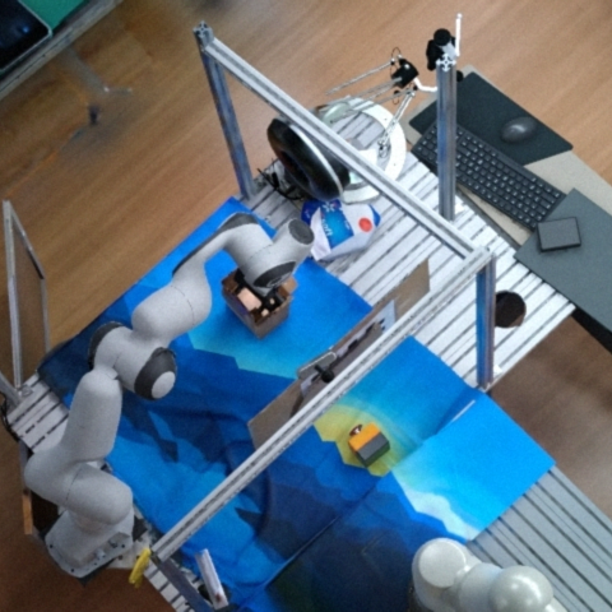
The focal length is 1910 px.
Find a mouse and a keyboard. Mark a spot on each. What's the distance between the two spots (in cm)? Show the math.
Mouse: at (522, 126), depth: about 477.2 cm
Keyboard: at (528, 207), depth: about 471.8 cm
Difference across the image: about 20.3 cm
Depth difference = 477.2 - 471.8 = 5.4 cm
Distance = sqrt(difference across the image^2 + depth difference^2) = sqrt(20.3^2 + 5.4^2) = 21.0 cm
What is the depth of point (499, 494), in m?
4.432
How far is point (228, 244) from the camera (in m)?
4.303
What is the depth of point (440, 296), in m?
3.722
